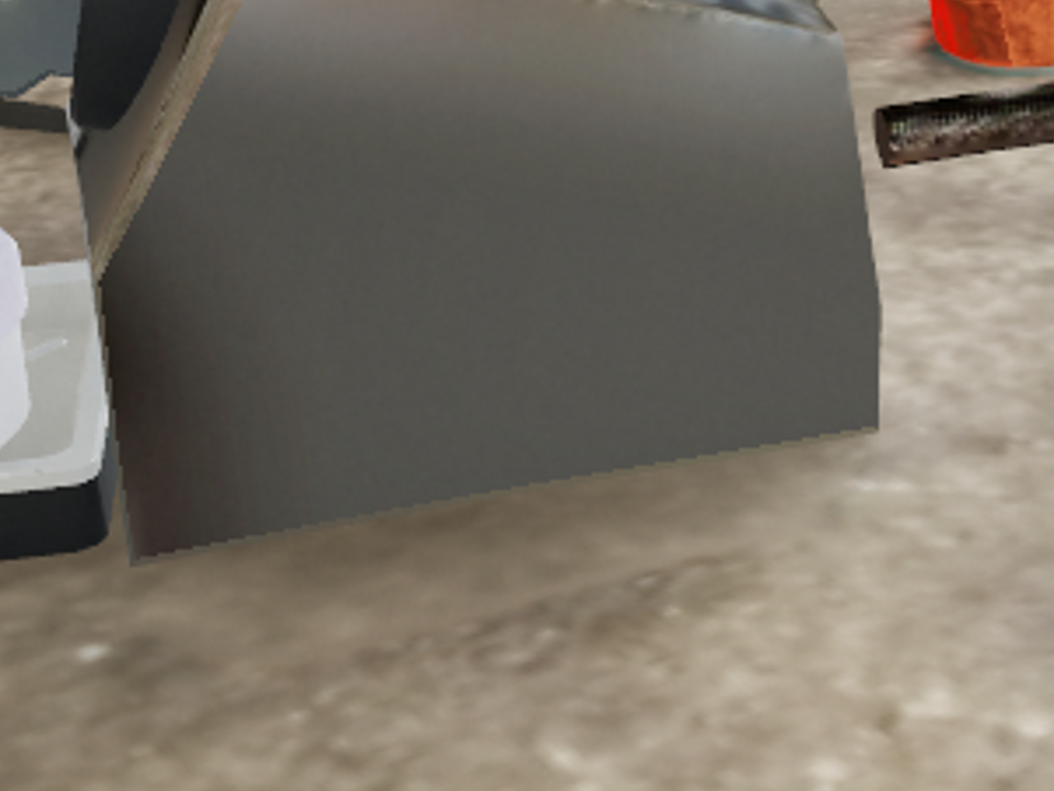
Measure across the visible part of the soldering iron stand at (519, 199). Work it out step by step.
Physical size ≈ 9.9 cm
Edges: (81, 199), (864, 199)
Size in the image = 864 − 81 = 783 px
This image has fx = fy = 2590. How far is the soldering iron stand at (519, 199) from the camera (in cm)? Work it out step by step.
Distance from the camera = focal length × physical size ÷ size in the image = 2590 × 9.9 ÷ 783 = 32.7 cm
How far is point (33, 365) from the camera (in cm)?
37.4
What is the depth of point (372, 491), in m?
0.33
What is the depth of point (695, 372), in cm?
34.1
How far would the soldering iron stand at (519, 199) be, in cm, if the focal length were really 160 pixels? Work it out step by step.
Distance from the camera = focal length × physical size ÷ size in the image = 160 × 9.9 ÷ 783 = 2.0 cm
